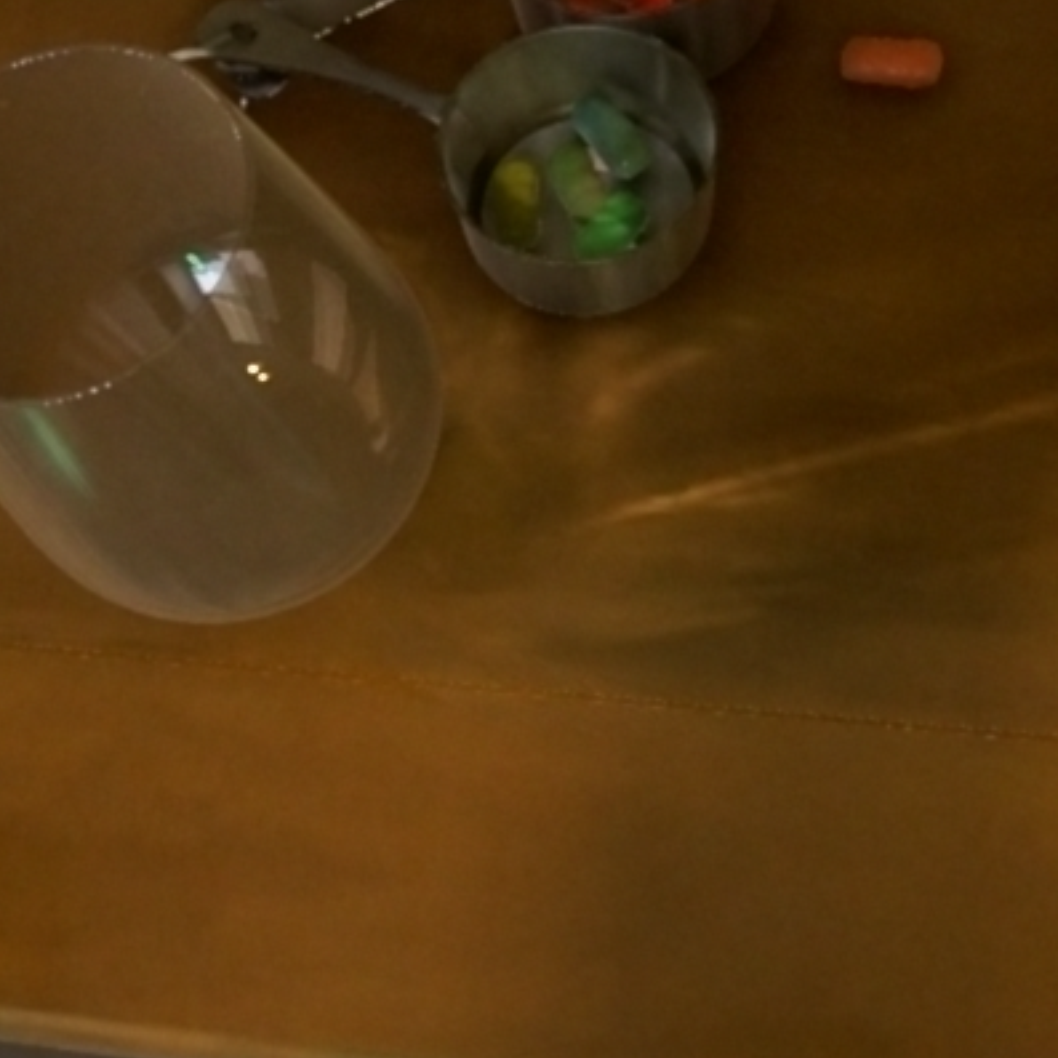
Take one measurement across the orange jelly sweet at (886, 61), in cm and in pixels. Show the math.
Real size ~ 2.4 cm
Edge pixels: (842, 58), (940, 65)
Apparent size = sqrt((940 - 842)**2 + (65 - 58)**2) = 98 px
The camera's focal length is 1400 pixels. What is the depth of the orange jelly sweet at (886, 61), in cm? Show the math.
Distance = focal length * real size / apparent size = 1400 * 2.4 / 98 = 34.3 cm
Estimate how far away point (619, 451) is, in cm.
32.5
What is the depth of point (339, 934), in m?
0.298
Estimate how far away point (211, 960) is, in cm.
29.9
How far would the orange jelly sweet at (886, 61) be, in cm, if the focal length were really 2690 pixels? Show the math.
Distance = focal length * real size / apparent size = 2690 * 2.4 / 98 = 65.9 cm
